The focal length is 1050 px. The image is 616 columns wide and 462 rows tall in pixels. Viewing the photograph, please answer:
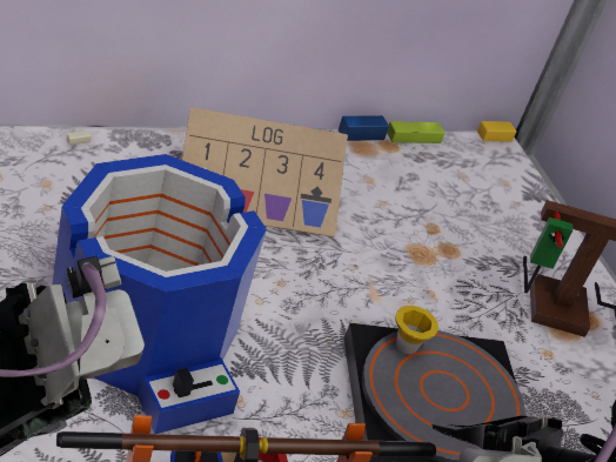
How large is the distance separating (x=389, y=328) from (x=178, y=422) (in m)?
0.265

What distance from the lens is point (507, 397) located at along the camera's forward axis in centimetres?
110.2

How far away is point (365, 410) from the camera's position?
41.43 inches

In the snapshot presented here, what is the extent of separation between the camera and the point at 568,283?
1.237 meters

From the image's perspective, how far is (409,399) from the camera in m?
1.067

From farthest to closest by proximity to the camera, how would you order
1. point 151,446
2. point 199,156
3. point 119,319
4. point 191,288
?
point 199,156
point 191,288
point 151,446
point 119,319

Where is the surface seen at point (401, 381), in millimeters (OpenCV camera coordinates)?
(93, 151, 1082)

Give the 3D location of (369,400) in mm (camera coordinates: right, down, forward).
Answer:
(60, 166, 1055)

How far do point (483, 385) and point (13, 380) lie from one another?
59.8 centimetres

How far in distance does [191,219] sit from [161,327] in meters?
0.161

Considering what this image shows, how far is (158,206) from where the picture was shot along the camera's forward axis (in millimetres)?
1090

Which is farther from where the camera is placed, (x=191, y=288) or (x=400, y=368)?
(x=400, y=368)

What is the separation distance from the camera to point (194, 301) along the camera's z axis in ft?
3.151

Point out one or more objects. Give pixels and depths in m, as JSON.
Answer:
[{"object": "brown stand", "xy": [567, 300], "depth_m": 1.253}, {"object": "bar", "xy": [207, 442], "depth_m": 0.834}, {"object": "blue block", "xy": [363, 132], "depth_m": 1.434}]

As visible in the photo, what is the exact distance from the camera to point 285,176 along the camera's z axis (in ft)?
4.162

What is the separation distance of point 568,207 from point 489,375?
21.3 cm

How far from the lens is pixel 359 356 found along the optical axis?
110.5cm

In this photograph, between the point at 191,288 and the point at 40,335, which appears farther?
the point at 191,288
